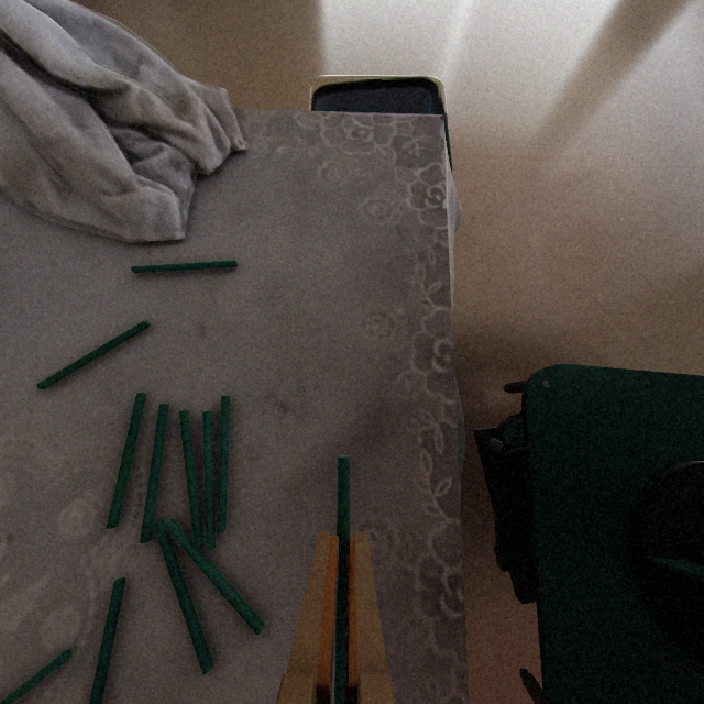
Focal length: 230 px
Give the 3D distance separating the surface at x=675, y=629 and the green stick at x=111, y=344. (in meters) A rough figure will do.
0.66 m

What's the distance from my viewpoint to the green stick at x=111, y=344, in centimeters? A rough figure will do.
16 cm

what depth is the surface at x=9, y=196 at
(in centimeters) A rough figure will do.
19 cm

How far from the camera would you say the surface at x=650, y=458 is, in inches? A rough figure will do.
13 in

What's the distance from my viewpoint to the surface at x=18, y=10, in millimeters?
126 mm

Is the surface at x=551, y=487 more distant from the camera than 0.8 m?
no

